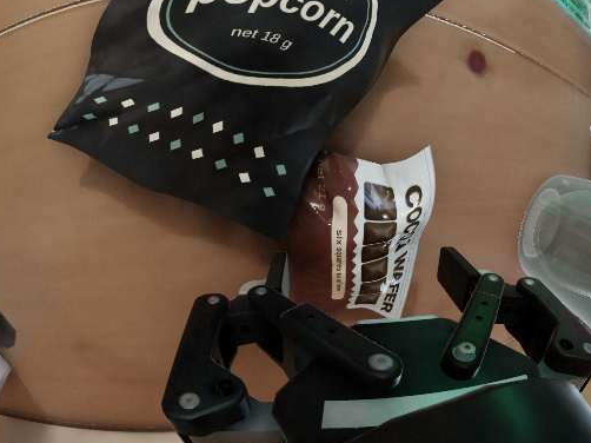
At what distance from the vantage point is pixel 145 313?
16.0 cm

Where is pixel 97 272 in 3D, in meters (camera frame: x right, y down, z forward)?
(-0.117, 0.028, 0.145)

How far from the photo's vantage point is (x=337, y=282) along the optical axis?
0.151m

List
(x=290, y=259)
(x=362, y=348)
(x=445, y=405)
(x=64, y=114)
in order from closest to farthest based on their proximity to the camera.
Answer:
(x=445, y=405) < (x=362, y=348) < (x=64, y=114) < (x=290, y=259)

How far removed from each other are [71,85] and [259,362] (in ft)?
0.681

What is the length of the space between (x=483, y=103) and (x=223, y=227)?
18.8 centimetres

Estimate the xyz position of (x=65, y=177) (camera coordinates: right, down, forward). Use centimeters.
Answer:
(-12.5, -2.5, 12.5)

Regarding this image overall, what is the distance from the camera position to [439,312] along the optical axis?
8.56 inches

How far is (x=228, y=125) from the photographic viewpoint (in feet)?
0.351

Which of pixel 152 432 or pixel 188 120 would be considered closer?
pixel 188 120

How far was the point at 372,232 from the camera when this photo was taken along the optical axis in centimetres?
13.2

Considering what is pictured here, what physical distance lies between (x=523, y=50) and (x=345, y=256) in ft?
0.718

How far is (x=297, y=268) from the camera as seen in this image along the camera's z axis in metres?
0.165

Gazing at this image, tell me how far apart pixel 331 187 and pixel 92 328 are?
0.175 metres

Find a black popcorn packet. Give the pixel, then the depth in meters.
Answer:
(183, 113), 0.102 meters

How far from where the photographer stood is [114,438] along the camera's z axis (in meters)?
0.174

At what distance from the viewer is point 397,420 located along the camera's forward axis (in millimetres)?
37

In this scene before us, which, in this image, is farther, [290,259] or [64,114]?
[290,259]
